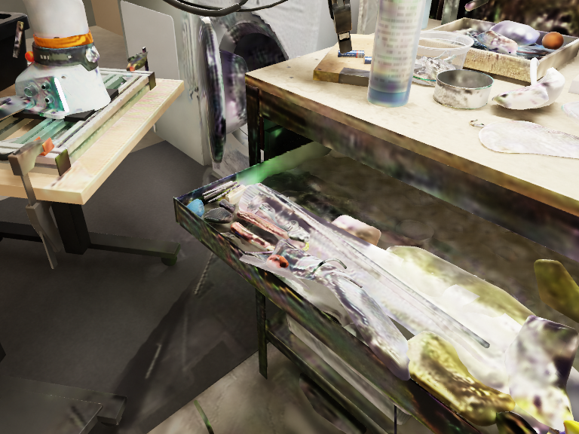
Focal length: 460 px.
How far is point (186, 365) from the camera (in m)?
1.43
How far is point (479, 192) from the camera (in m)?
0.62
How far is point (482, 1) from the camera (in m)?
1.00
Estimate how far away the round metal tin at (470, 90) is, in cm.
68.6
